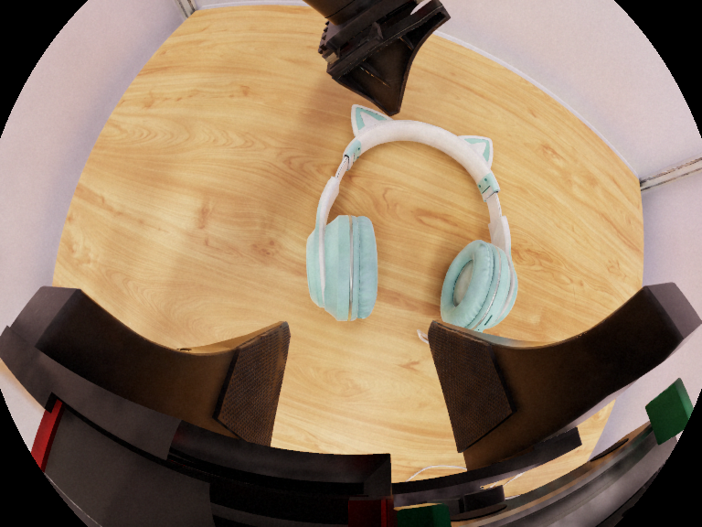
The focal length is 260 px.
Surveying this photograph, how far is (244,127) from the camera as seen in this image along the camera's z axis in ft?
0.878

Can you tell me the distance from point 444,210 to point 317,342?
0.198m

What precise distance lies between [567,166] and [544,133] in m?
0.066

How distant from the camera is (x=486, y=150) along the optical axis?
25.1 centimetres

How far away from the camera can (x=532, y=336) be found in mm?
265

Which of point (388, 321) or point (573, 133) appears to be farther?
point (573, 133)

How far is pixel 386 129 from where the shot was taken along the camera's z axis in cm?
24.4

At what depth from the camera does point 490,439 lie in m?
0.064

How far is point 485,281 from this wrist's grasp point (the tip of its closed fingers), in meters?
0.118

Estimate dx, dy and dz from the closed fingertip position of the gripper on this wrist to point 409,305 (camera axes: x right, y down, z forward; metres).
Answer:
(0.056, 0.016, 0.134)

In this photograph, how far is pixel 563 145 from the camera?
295mm

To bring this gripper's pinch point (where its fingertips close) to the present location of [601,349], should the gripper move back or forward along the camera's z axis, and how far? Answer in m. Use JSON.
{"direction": "back", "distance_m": 0.097}

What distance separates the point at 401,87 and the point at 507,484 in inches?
21.55

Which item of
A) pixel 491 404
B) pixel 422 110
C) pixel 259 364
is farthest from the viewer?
pixel 422 110

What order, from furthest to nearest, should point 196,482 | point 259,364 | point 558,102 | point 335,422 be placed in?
point 558,102
point 335,422
point 259,364
point 196,482

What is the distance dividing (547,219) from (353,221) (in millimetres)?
284

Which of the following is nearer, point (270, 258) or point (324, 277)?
point (324, 277)

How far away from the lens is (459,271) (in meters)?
0.243

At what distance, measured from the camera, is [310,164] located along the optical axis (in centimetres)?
26.7

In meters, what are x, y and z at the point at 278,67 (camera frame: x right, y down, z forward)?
(-0.102, -0.276, 0.278)

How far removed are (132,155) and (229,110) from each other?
168 millimetres

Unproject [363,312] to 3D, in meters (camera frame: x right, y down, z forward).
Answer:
(0.009, 0.037, 0.194)

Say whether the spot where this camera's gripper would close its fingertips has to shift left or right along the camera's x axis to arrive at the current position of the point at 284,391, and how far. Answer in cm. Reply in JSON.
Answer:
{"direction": "left", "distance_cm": 7.6}

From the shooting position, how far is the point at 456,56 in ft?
0.973

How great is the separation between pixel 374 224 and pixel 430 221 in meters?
0.063

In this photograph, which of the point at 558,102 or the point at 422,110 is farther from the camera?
the point at 558,102

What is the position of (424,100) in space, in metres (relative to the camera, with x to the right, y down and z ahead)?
(0.098, -0.216, 0.283)
